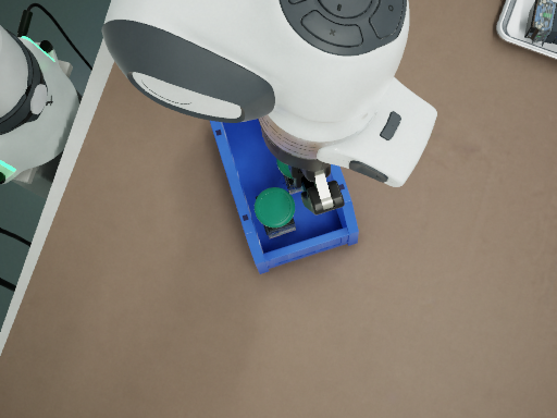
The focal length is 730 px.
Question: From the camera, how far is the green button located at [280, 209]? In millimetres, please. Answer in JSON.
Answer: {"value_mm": 710}

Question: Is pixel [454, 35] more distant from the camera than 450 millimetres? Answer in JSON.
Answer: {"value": true}

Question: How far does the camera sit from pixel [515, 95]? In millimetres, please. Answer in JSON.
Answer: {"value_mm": 808}

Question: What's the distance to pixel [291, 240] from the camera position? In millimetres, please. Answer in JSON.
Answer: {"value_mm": 785}

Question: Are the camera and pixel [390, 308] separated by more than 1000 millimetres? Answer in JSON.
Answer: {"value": false}

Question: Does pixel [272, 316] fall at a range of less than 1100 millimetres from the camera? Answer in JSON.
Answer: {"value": true}

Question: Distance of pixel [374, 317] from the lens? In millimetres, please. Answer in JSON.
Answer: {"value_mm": 773}

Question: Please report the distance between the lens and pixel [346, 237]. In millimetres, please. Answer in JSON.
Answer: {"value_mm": 754}

